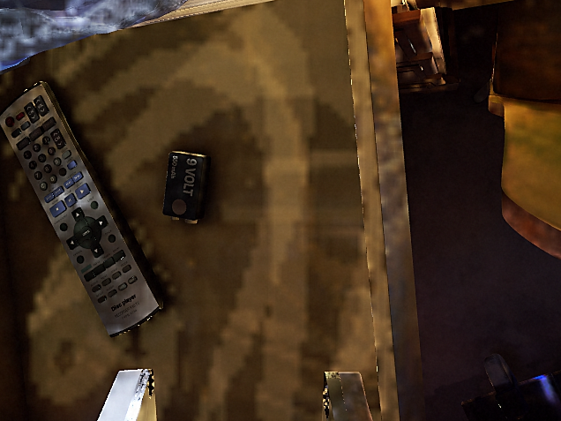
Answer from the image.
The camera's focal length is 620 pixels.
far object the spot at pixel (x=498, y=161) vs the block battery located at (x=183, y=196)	The spot at pixel (x=498, y=161)
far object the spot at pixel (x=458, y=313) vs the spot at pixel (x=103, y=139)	The spot at pixel (x=458, y=313)
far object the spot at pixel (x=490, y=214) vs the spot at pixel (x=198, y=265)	The spot at pixel (x=490, y=214)
